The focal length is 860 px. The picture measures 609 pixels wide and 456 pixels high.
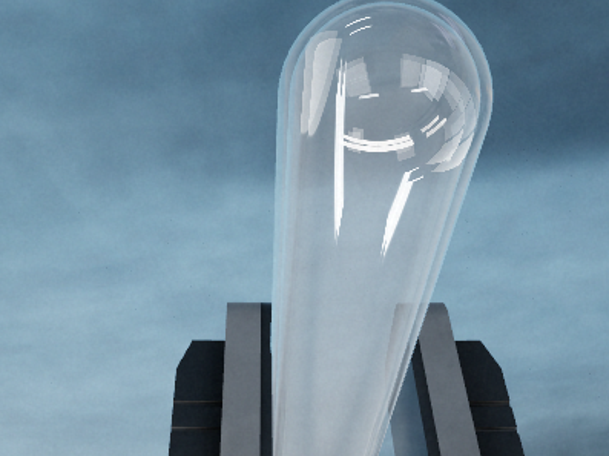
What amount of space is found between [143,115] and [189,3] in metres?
0.026

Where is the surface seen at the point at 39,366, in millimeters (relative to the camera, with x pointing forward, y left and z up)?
(218, 68, -36)

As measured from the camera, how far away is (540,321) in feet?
0.674

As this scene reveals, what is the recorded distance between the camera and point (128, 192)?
0.159 m

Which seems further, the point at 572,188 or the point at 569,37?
the point at 572,188

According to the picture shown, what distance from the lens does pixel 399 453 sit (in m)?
0.130

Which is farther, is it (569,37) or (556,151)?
(556,151)

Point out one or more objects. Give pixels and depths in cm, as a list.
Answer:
- glass test tube [358,123]: 7.0 cm

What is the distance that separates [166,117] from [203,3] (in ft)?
0.084

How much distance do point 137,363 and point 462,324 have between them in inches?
3.22

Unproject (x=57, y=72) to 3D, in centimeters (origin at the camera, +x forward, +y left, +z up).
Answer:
(13.2, 3.9, 2.4)

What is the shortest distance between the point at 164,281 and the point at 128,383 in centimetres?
5.5

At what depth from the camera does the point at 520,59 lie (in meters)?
0.134

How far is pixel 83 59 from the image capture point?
0.427 ft

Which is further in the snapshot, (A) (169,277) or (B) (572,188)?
(A) (169,277)

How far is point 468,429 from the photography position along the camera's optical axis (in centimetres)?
11.3

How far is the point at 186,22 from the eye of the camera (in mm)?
125

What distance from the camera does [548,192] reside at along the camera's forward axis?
0.535ft
